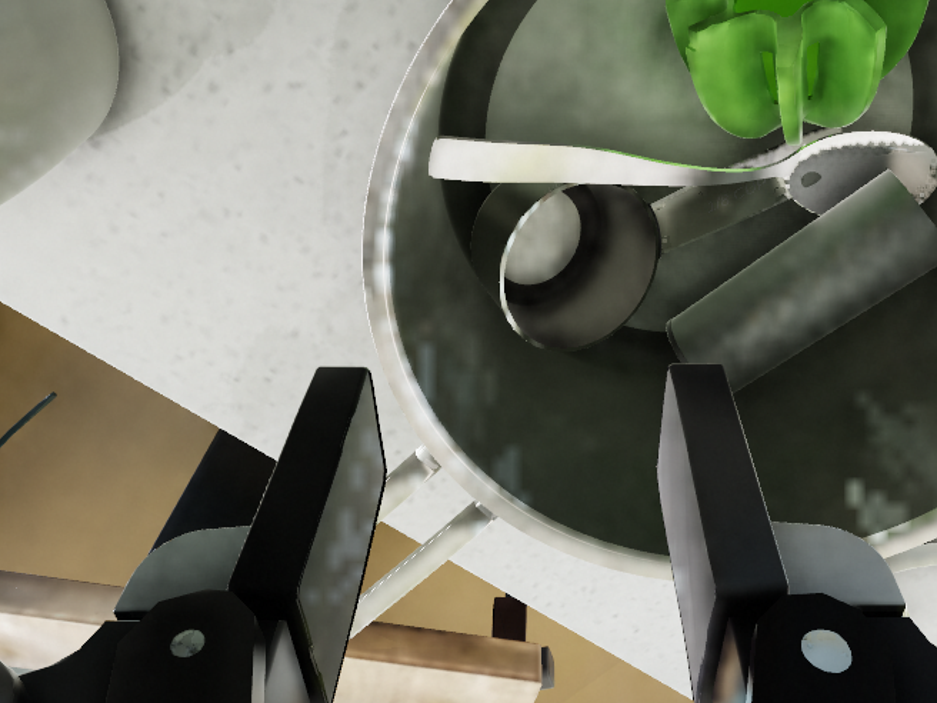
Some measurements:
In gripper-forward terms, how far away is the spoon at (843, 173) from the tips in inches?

approximately 5.6 inches

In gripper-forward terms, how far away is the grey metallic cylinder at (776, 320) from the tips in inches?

approximately 4.3 inches

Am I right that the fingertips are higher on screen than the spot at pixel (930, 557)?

yes

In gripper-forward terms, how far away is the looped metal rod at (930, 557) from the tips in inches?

approximately 5.3 inches

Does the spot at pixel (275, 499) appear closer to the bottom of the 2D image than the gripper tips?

yes

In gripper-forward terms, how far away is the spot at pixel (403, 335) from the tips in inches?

approximately 2.2 inches

